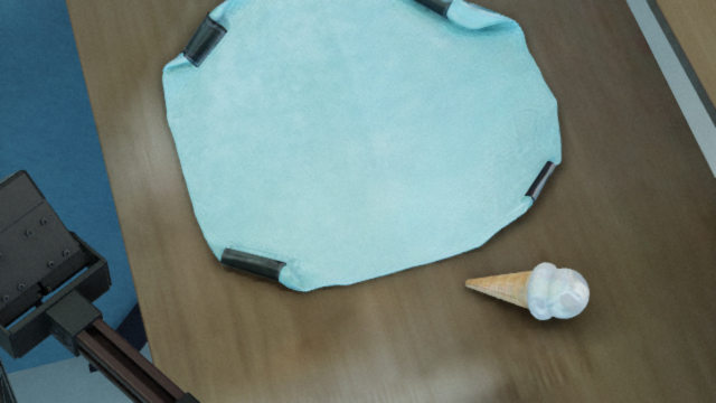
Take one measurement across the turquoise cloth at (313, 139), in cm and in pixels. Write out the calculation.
True span ≈ 31.3 cm
Opposite edges: (179, 157), (556, 108)
Apparent span = √((556 − 179)² + (157 − 108)²) = 380 px
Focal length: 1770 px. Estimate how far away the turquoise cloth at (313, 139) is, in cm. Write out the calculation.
Depth = focal length × true span / apparent span = 1770 × 31.3 / 380 = 145.8 cm
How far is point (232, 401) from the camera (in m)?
1.320
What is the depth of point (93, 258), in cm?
111.4
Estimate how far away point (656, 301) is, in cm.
136.0
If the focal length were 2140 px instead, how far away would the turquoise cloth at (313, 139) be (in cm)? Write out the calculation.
Depth = focal length × true span / apparent span = 2140 × 31.3 / 380 = 176.3 cm
